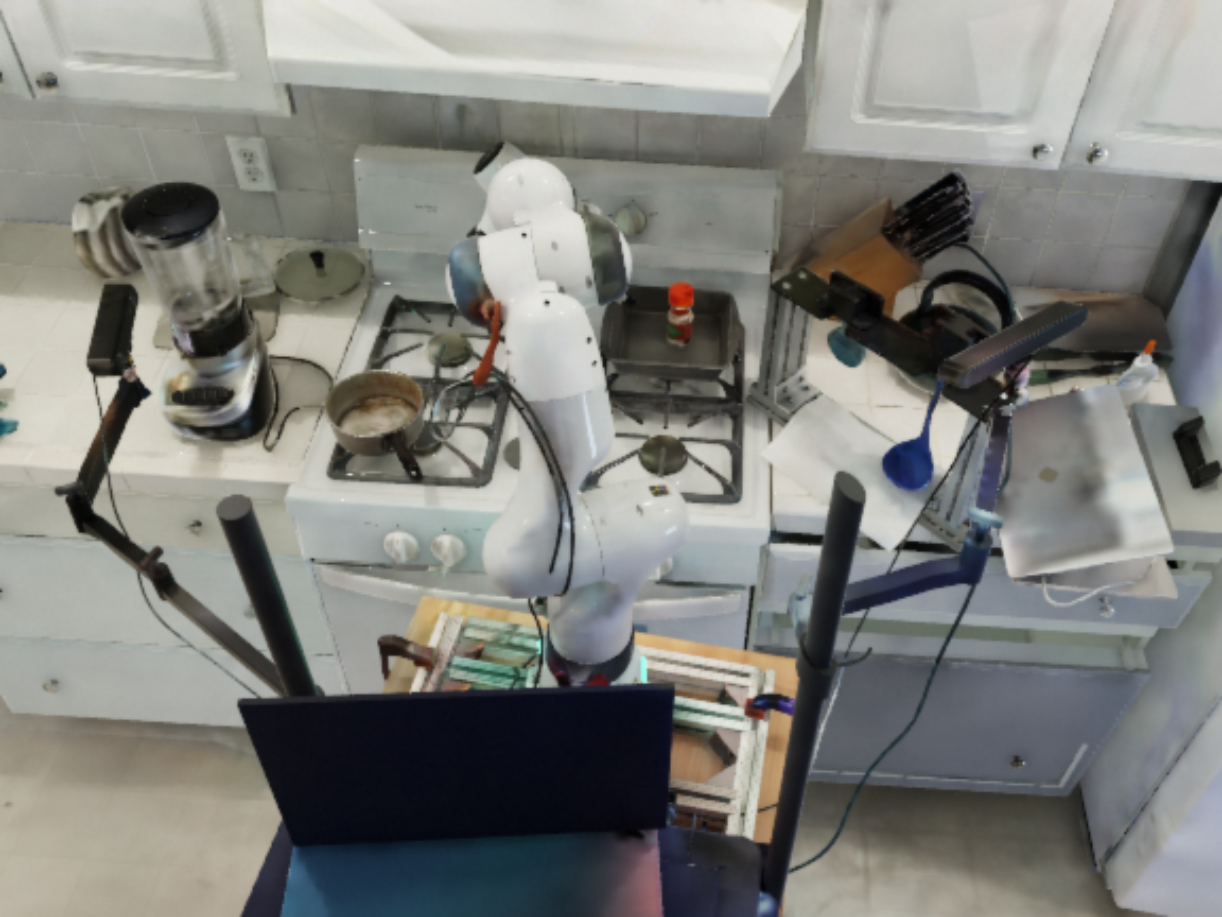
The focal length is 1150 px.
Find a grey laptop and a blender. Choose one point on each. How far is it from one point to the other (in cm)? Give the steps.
Grey laptop: pixel (1053, 525), depth ~ 177.9 cm
Blender: pixel (223, 414), depth ~ 184.3 cm
Difference across the image ~ 131.8 cm
Depth difference = 184.3 - 177.9 = 6.4 cm
Distance = sqrt(difference across the image**2 + depth difference**2) = sqrt(131.8**2 + 6.4**2) = 132.0 cm
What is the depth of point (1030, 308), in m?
2.195
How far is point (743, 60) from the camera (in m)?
1.493
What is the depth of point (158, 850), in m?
2.344
